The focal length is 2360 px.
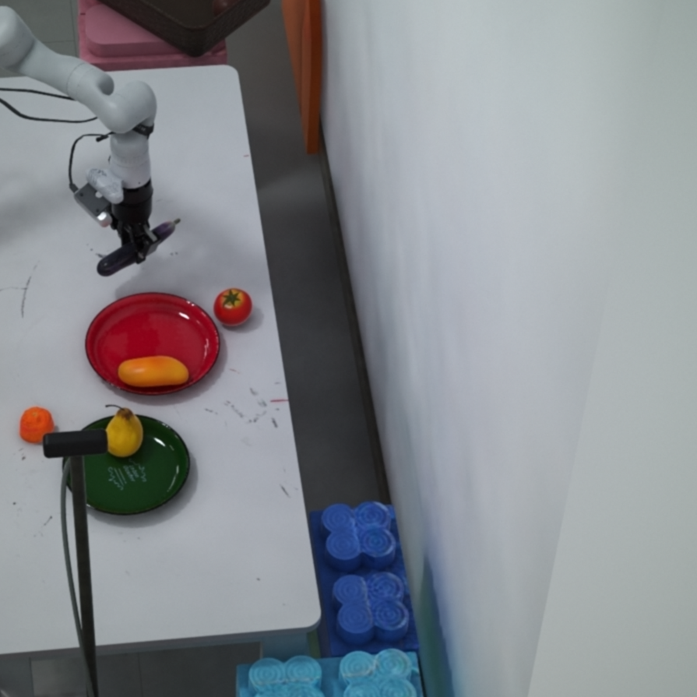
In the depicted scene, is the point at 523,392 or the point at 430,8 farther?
the point at 430,8

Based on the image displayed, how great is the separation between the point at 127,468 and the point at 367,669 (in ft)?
1.867

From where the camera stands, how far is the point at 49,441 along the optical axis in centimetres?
324.6

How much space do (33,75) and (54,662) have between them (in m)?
1.164

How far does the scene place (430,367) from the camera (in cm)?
420.0

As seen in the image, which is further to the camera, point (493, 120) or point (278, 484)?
point (278, 484)

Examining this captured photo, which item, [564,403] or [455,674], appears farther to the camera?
[455,674]

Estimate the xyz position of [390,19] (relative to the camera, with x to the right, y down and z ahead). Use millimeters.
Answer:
(78, -608, 4362)

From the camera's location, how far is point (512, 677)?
3631 millimetres

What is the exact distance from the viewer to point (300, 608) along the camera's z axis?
4052 mm

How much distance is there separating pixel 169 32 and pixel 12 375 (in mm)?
1004

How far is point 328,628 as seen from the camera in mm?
4156

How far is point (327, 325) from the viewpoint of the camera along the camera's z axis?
5.237 m

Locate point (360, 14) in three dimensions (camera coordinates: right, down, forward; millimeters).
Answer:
(24, -674, 4757)

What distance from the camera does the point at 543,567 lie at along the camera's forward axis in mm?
3329

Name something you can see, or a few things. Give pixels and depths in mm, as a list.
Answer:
- yellow pear (122,443): 4199 mm
- orange fruit (34,418): 4232 mm
- purple eggplant (110,262): 4419 mm
- red fruit (234,308): 4416 mm
- yellow orange mango (144,367): 4312 mm

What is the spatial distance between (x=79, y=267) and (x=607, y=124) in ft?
6.411

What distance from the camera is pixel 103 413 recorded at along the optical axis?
14.128 feet
